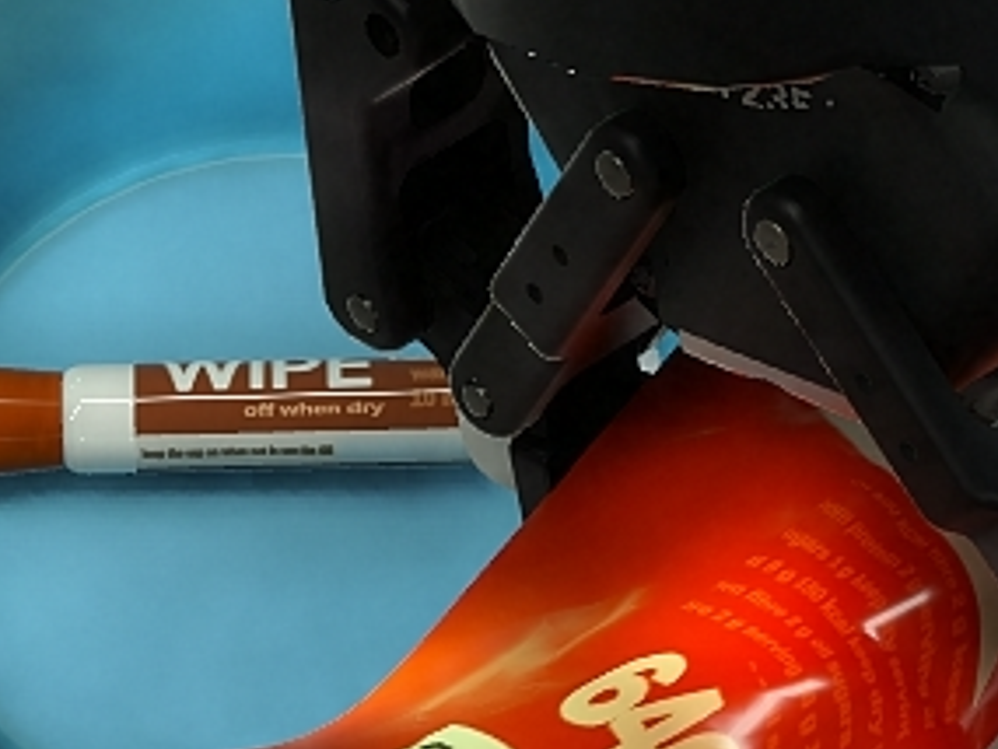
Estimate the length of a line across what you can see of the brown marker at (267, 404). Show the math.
Actual size ≈ 1.7 cm
Edge pixels: (267, 360), (269, 468)
Apparent size = √((269 − 267)² + (468 − 360)²) = 108 px
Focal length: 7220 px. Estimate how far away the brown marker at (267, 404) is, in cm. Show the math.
Depth = focal length × actual size / apparent size = 7220 × 1.7 / 108 = 113.6 cm
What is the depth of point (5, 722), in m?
1.109
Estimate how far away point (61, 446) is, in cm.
111.1
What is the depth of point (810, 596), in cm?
81.8
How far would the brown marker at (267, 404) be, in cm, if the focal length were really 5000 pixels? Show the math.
Depth = focal length × actual size / apparent size = 5000 × 1.7 / 108 = 78.7 cm
